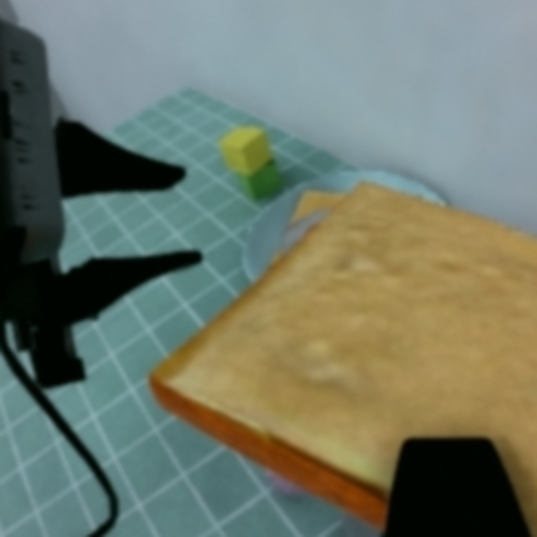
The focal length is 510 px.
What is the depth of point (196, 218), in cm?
52.6
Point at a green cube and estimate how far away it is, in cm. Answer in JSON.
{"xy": [267, 177], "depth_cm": 50.1}
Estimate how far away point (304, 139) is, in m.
0.571
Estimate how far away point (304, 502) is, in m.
0.316
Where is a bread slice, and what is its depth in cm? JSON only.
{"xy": [362, 355], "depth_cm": 13.0}
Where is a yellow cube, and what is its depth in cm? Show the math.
Position in the image: (249, 144)
Opposite edges: (224, 158), (268, 143)
Size in the image = √((268 − 224)² + (158 − 143)²) = 46 px
Actual size ≈ 4.6 cm
Distance from the camera = focal length × actual size / size in the image = 510 × 4.6 / 46 = 51.0 cm
